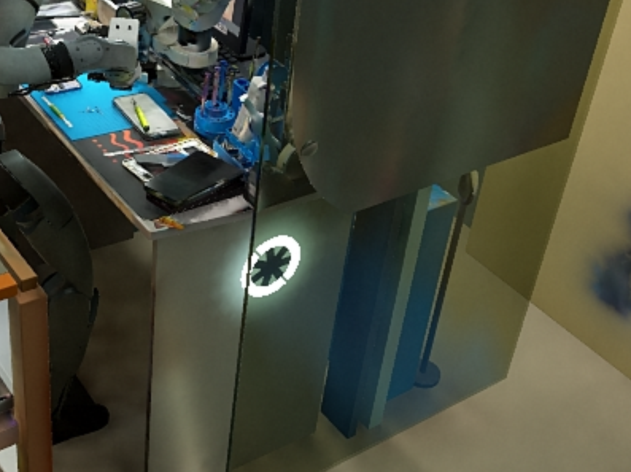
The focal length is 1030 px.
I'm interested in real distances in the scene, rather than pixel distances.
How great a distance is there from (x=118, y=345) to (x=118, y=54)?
1042mm

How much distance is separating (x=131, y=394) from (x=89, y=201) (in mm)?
578

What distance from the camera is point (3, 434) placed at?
1456mm

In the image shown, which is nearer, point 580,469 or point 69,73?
point 69,73

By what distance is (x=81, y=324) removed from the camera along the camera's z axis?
2058 millimetres

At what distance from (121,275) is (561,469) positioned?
3.946ft

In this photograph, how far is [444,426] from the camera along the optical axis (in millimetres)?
2399

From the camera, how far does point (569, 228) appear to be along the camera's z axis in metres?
2.63

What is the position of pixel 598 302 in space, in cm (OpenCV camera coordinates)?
(71.9, 16.9, 262.1)

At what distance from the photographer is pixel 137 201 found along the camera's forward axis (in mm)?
1736

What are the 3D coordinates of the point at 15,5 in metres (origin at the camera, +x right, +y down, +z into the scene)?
(-0.458, -0.351, 1.555)

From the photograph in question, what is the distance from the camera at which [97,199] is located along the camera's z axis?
2.69 metres

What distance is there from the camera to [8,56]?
5.016ft

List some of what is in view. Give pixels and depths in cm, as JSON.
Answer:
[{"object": "black desk mat", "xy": [126, 191], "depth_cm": 175.5}, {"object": "white microscope", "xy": [180, 10], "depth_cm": 191.0}, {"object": "grey phone screen", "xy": [154, 115], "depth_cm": 194.9}]

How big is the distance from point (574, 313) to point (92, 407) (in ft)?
4.12

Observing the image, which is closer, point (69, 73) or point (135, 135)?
point (69, 73)

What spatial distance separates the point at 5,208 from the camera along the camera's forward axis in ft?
5.98

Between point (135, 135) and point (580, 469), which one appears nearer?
point (135, 135)
